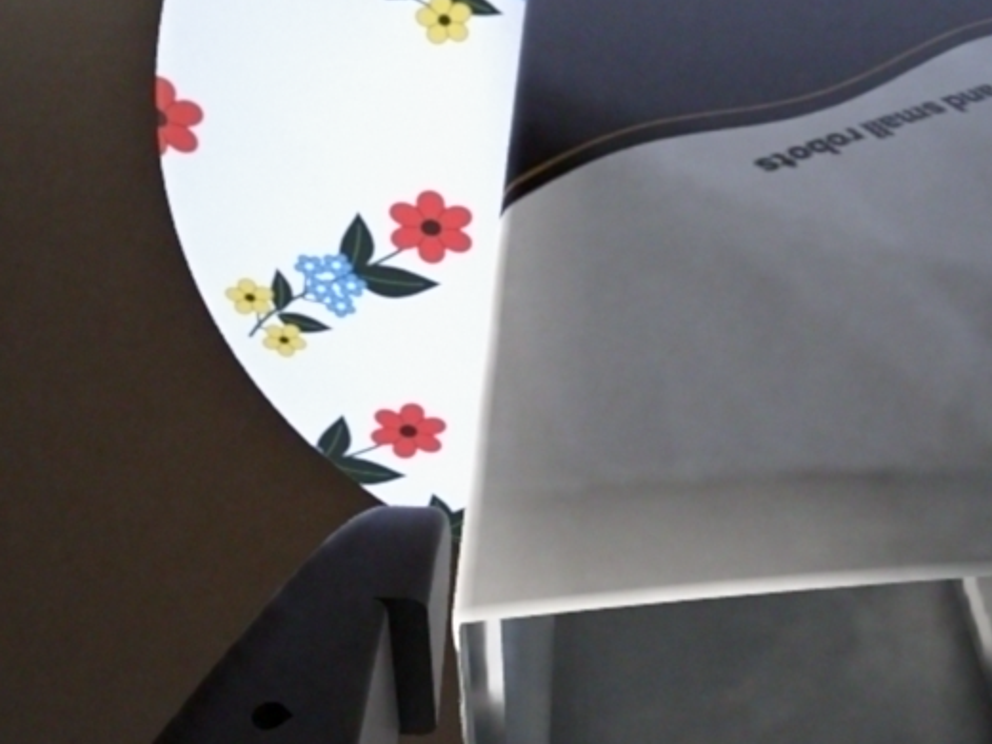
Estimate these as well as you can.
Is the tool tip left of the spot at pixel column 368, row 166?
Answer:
No
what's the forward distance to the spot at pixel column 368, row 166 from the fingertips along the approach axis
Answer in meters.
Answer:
0.032
